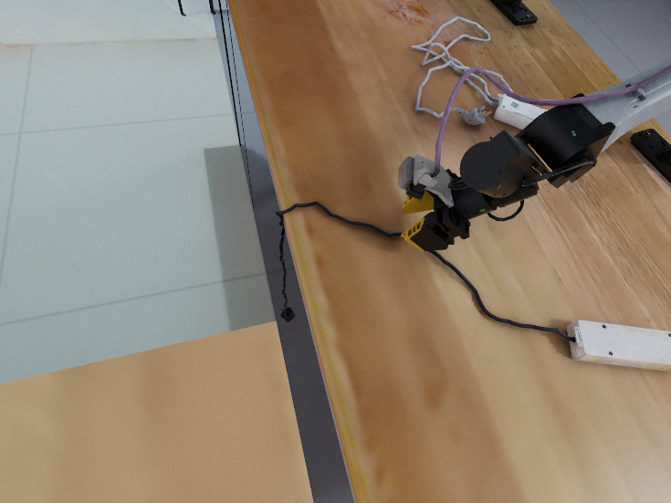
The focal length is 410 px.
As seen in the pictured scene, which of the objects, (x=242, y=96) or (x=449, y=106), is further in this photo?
(x=242, y=96)

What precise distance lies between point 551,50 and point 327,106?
2.109 feet

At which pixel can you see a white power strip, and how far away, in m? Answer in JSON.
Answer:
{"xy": [611, 344], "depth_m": 0.573}

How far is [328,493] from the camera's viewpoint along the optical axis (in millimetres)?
1128

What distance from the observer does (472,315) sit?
611 millimetres

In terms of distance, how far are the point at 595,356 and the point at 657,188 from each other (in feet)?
1.498

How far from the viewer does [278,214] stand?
666 millimetres

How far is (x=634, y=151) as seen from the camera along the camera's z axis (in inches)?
32.89

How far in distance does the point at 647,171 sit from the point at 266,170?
1278 millimetres

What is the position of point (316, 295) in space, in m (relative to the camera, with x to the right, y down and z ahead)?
(-0.027, 0.064, 0.604)

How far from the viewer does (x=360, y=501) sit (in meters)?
0.481

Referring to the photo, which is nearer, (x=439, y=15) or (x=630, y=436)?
(x=630, y=436)

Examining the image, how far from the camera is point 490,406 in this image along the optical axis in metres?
0.546

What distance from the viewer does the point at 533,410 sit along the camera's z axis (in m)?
0.548

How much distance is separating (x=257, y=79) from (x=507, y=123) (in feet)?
1.735

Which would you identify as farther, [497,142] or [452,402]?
[452,402]

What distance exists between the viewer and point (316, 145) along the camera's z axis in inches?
29.62

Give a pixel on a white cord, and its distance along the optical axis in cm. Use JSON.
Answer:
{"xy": [419, 47], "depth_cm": 92.9}

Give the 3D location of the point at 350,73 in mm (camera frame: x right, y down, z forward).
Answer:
(33, -385, 867)

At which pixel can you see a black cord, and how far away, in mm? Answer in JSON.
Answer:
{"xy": [289, 315], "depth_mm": 1068}
